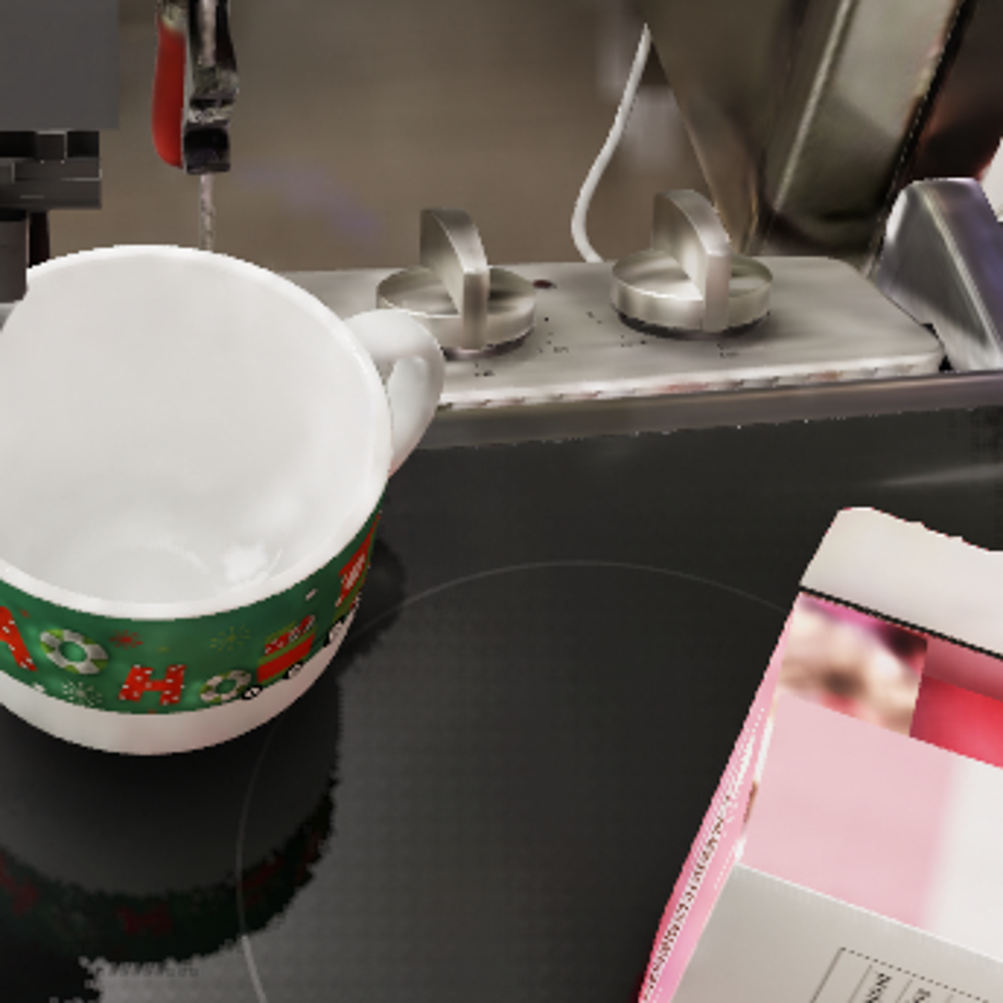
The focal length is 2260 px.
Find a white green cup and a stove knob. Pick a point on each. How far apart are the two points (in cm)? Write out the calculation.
White green cup: pixel (138, 386), depth ≈ 63.9 cm
Stove knob: pixel (724, 287), depth ≈ 70.8 cm
Gap in the image plane ≈ 18.5 cm
Depth gap = 70.8 - 63.9 = 6.9 cm
Total distance = sqrt(gap in the image plane^2 + depth gap^2) = sqrt(18.5^2 + 6.9^2) = 19.7 cm
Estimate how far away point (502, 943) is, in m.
0.57
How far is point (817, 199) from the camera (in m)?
1.82
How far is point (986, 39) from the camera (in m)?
1.71
